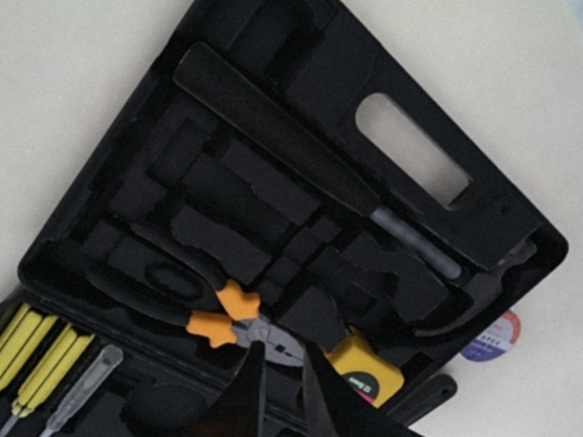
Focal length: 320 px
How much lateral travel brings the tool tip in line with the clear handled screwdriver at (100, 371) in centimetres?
11.5 cm to the left
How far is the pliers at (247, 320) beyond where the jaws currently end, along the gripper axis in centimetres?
6.4 cm
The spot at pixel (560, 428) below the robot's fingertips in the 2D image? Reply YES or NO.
YES
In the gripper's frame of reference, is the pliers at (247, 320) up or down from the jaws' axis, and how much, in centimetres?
1.6 cm down
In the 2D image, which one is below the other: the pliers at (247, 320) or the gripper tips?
the gripper tips
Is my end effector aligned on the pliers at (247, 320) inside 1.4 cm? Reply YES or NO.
NO
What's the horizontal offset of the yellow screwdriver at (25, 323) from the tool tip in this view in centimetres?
15.2 cm to the left
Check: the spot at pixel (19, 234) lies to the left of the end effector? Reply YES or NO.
YES
